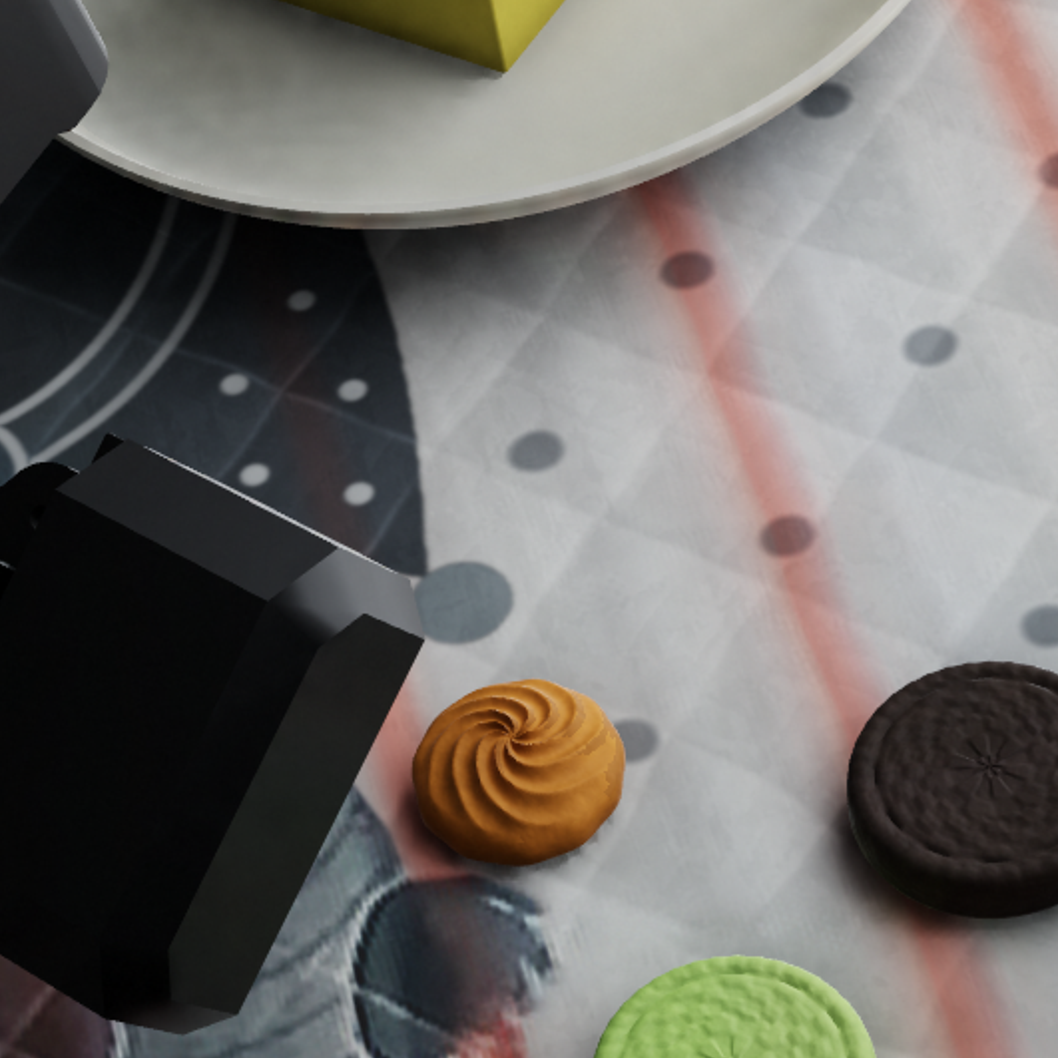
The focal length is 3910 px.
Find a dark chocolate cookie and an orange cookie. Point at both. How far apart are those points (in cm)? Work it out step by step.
Dark chocolate cookie: at (925, 797), depth: about 58.3 cm
Orange cookie: at (511, 774), depth: about 59.8 cm
Gap across the image: about 6.1 cm
Depth gap = 59.8 - 58.3 = 1.5 cm
Straight-line distance = sqrt(gap across the image^2 + depth gap^2) = sqrt(6.1^2 + 1.5^2) = 6.3 cm
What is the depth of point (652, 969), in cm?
58.5
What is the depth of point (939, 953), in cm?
57.8
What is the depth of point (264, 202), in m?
0.657
